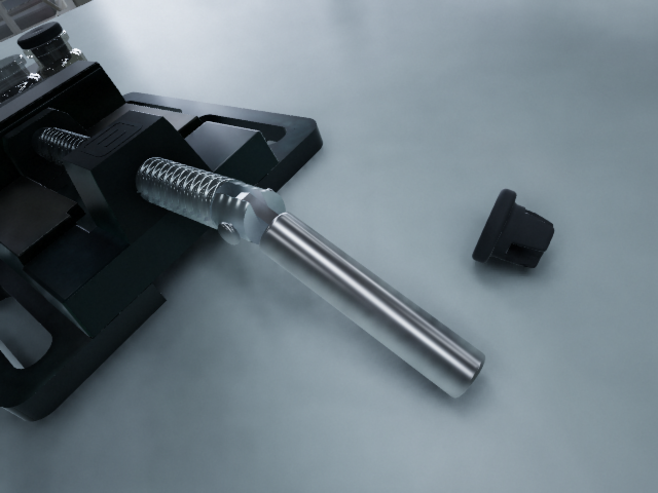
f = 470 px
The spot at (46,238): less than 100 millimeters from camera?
no
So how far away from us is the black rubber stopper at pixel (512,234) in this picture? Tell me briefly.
Around 107 millimeters.
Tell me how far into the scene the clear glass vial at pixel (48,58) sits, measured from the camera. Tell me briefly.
About 199 millimeters.
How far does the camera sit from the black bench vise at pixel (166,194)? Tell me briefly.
Maybe 118 millimeters.
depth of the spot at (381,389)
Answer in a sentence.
The depth is 104 millimeters.
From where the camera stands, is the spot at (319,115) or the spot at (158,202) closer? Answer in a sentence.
The spot at (158,202) is closer to the camera.
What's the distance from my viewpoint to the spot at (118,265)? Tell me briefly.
Around 131 millimeters.
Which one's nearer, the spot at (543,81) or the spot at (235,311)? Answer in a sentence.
It's the spot at (235,311).
